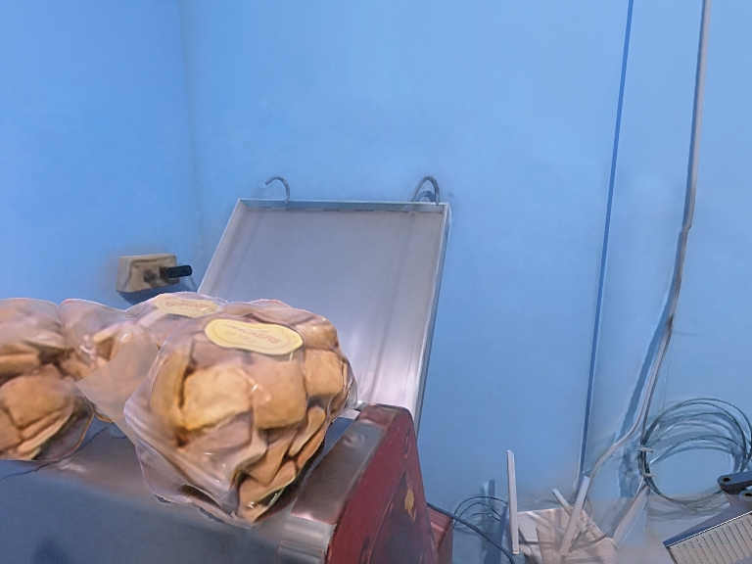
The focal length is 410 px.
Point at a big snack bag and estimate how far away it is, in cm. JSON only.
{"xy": [245, 385], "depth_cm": 22.4}
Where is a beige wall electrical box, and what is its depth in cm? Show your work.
Position in the image: (136, 269)
Edge pixels: (152, 254), (154, 287)
Size in pixels = sqrt((154 - 152)^2 + (287 - 254)^2) = 33 px
Real size: about 7.4 cm
Depth = focal length * real size / size in pixels = 410 * 7.4 / 33 = 91.9 cm
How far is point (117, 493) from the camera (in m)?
0.274
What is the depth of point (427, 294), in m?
0.709
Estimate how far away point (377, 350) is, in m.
0.679
